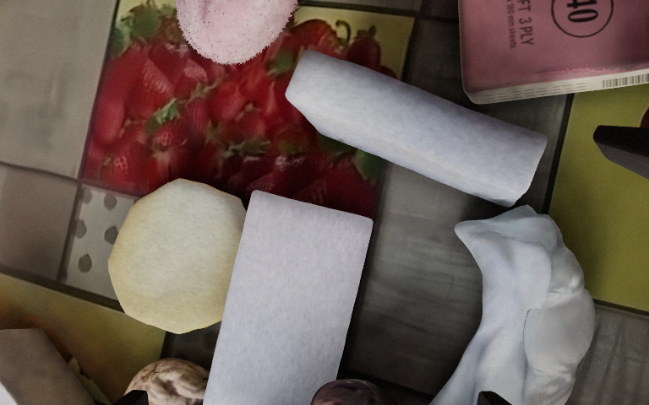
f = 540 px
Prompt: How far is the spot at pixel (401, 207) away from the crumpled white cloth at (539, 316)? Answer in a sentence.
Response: The real-world distance between the spot at pixel (401, 207) and the crumpled white cloth at (539, 316) is approximately 0.073 m.

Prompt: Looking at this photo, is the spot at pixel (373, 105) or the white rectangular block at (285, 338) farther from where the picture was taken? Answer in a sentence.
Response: Of the spot at pixel (373, 105) and the white rectangular block at (285, 338), the more distant from the viewpoint is the white rectangular block at (285, 338).

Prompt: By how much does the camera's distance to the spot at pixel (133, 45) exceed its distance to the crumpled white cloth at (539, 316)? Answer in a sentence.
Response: The depth of the spot at pixel (133, 45) exceeds that of the crumpled white cloth at (539, 316) by 0.092 m.

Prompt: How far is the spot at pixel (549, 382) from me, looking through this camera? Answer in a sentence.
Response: Measured from the camera, the spot at pixel (549, 382) is 0.189 m away.

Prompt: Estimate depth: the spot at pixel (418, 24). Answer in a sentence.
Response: The spot at pixel (418, 24) has a depth from the camera of 0.237 m.

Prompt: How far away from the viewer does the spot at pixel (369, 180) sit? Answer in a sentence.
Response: The spot at pixel (369, 180) appears at a camera distance of 0.237 m.

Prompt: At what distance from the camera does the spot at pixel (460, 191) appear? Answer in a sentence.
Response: From where the picture was taken, the spot at pixel (460, 191) is about 0.227 m away.

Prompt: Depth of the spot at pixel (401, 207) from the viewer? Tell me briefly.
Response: The depth of the spot at pixel (401, 207) is 0.233 m.

